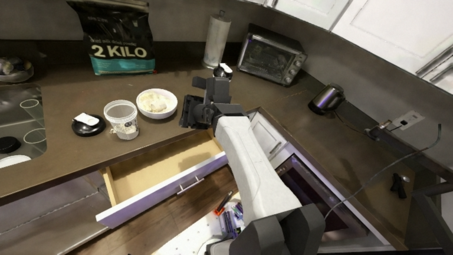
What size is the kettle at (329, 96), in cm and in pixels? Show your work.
Actual size ~ 15.0 cm
Edges: (322, 89), (339, 106)
Apparent size = sqrt((339 - 322)**2 + (106 - 89)**2) = 24 px
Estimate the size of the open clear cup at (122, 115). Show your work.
Actual size ~ 14.7 cm
Edges: (113, 101), (136, 135)
Apparent size = sqrt((136 - 113)**2 + (135 - 101)**2) = 41 px
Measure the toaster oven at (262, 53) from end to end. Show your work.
Actual size ~ 44.9 cm
Edges: (241, 46), (301, 66)
Apparent size = sqrt((301 - 241)**2 + (66 - 46)**2) = 63 px
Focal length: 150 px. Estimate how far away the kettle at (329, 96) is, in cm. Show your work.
Distance = focal length * actual size / apparent size = 150 * 15.0 / 24 = 93.8 cm
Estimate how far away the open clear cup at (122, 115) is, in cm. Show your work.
Distance = focal length * actual size / apparent size = 150 * 14.7 / 41 = 53.8 cm
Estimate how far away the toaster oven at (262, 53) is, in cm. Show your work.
Distance = focal length * actual size / apparent size = 150 * 44.9 / 63 = 106.9 cm
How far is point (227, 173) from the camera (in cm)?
161.2
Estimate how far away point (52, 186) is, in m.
0.457
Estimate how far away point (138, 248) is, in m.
1.063
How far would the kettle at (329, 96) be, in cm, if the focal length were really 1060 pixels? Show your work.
Distance = focal length * actual size / apparent size = 1060 * 15.0 / 24 = 662.5 cm
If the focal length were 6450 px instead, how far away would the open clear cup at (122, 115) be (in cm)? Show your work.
Distance = focal length * actual size / apparent size = 6450 * 14.7 / 41 = 2312.6 cm
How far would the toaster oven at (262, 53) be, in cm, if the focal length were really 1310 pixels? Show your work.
Distance = focal length * actual size / apparent size = 1310 * 44.9 / 63 = 933.6 cm
